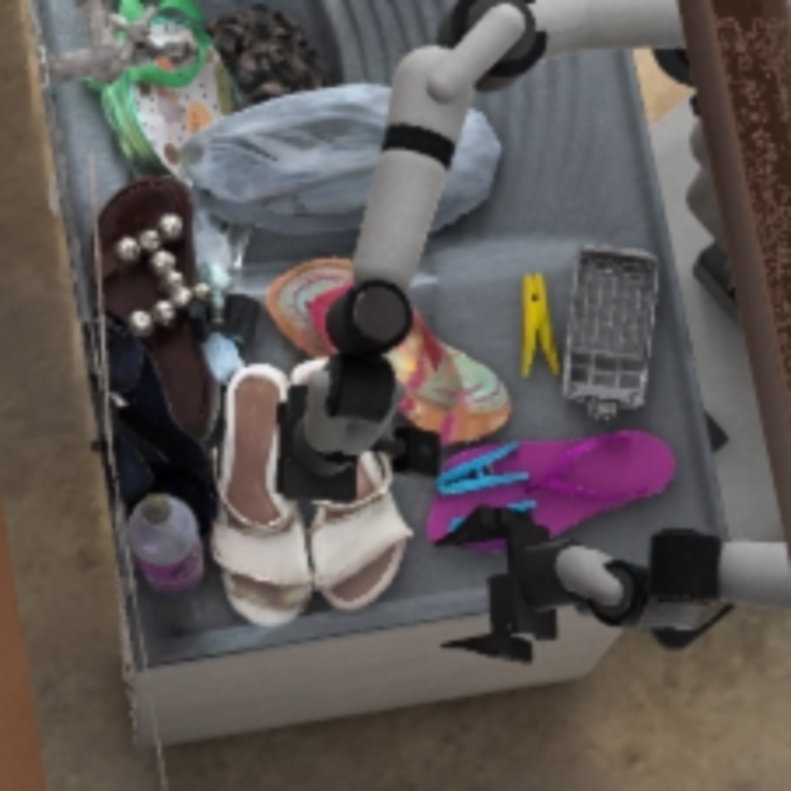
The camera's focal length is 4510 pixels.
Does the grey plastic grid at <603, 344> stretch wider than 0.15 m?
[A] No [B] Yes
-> A
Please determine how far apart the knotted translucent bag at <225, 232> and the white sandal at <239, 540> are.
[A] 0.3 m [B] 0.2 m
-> A
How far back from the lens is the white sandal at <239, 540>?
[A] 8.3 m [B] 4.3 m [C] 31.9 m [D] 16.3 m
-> B
